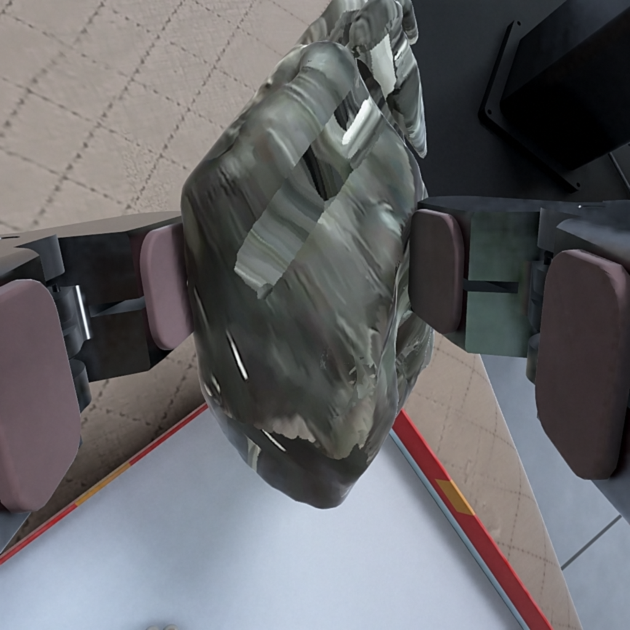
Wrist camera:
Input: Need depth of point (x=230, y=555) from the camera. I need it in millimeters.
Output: 241 millimeters
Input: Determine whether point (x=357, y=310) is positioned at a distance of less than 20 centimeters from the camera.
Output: yes
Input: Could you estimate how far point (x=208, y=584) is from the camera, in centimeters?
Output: 23.4 centimeters
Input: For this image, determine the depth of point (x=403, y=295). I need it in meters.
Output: 0.141 meters
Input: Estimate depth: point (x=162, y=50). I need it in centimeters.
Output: 28.0 centimeters
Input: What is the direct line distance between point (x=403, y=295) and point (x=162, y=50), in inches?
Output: 9.2 inches
